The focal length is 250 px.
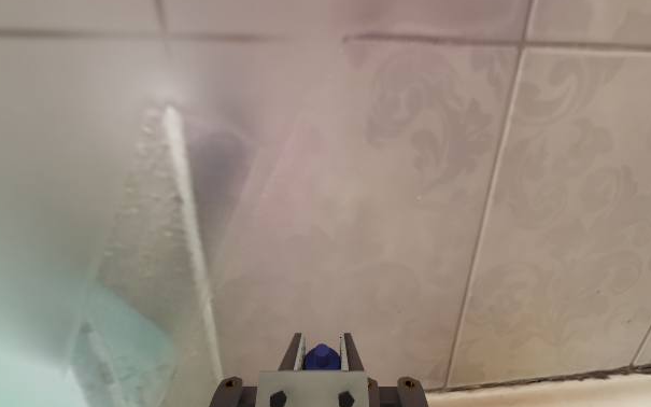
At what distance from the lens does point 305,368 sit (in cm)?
15.3

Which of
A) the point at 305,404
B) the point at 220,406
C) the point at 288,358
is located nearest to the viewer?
the point at 305,404

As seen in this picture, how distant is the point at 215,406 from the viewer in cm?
10.2

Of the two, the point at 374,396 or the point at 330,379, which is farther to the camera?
the point at 374,396

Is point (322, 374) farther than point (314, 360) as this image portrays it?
No

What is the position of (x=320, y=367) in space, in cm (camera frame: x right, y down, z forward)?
(-0.3, 10.4, 15.2)

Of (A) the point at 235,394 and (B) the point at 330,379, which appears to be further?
(A) the point at 235,394

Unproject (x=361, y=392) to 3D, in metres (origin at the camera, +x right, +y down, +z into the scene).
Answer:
(0.009, 0.047, 0.059)

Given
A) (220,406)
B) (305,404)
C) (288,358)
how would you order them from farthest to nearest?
(288,358), (220,406), (305,404)

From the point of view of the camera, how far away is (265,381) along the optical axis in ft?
0.199

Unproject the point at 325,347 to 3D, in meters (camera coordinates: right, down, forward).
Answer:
(0.000, 0.094, 0.155)

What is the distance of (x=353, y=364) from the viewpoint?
0.453 ft

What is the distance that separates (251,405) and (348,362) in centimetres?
5.5

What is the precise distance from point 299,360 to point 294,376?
0.100m

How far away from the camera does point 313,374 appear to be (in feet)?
0.201

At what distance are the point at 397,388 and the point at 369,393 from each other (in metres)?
0.017

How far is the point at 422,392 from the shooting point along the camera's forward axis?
0.109 metres

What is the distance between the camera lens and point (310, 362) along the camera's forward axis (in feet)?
0.512

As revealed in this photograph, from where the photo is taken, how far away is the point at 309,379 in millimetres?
61

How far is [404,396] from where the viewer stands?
10.6 cm
